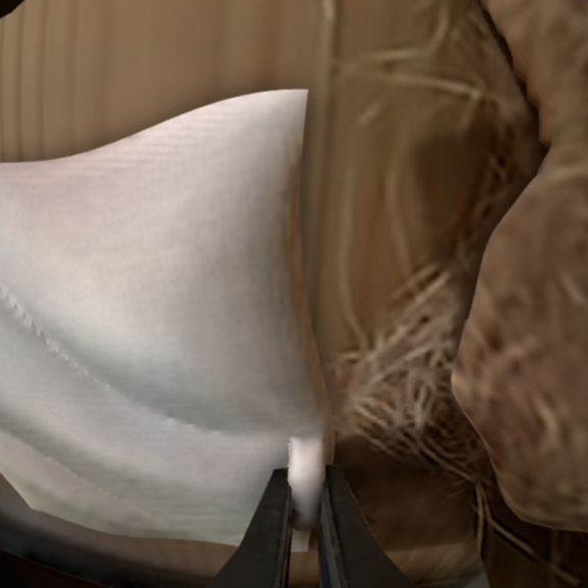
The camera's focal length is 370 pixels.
Input: What's the range from the camera to the white cloth located at (109, 367)?
Options: 22.5cm | 13.0cm | 7.6cm
Output: 7.6cm
Input: distance from camera to point (184, 527)?
Options: 21.9cm | 10.6cm | 92.3cm | 44.9cm
Output: 10.6cm
Input: How far does point (518, 211) lie from the point of view of this shot?
Options: 1.8cm | 3.1cm | 5.2cm
Output: 5.2cm
Input: From the camera's point of view, which is nearer: point (78, 411) or point (19, 189)?
Options: point (78, 411) | point (19, 189)
Output: point (19, 189)
Input: If I drew a straight line from point (6, 239) to the white cloth located at (109, 367), how long would it be?
Options: 7.5cm | 3.8cm | 14.6cm
Output: 3.8cm
Input: Estimate how far point (78, 411) lies from point (184, 527) in the physical scene.
Options: 5.9cm | 3.6cm | 9.8cm
Output: 5.9cm
